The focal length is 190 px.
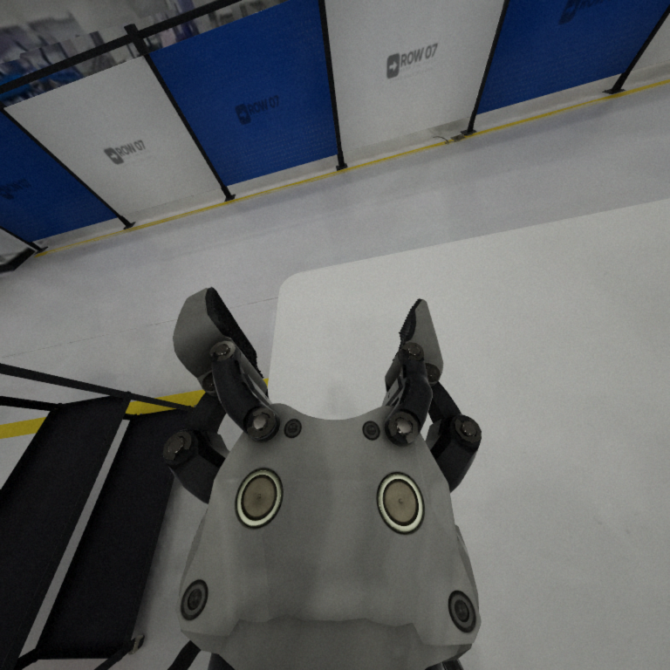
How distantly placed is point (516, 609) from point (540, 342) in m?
0.29

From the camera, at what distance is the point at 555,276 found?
1.070ft

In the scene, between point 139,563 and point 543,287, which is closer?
point 543,287

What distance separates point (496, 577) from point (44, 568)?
3.734 ft

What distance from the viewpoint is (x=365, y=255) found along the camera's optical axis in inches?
59.43

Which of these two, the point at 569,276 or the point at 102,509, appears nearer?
the point at 569,276

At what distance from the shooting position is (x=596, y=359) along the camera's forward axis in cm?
25.4

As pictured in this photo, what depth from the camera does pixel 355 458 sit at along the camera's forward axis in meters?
0.06

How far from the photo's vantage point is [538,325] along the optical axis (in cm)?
29.0

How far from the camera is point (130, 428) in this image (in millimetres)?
1061

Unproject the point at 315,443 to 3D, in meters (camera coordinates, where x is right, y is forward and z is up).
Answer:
(-0.006, 0.062, -0.035)

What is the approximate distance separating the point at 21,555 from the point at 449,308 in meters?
1.36

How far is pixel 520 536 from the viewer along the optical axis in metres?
0.19

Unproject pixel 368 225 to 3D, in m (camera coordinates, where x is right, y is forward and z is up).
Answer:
(0.294, 1.696, 0.958)

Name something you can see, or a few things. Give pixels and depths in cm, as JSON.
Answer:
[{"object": "rack", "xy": [127, 516], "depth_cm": 85.7}]

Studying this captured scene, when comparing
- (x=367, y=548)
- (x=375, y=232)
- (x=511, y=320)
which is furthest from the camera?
(x=375, y=232)

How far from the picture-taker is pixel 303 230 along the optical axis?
1843 millimetres

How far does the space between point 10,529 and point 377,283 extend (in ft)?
4.46
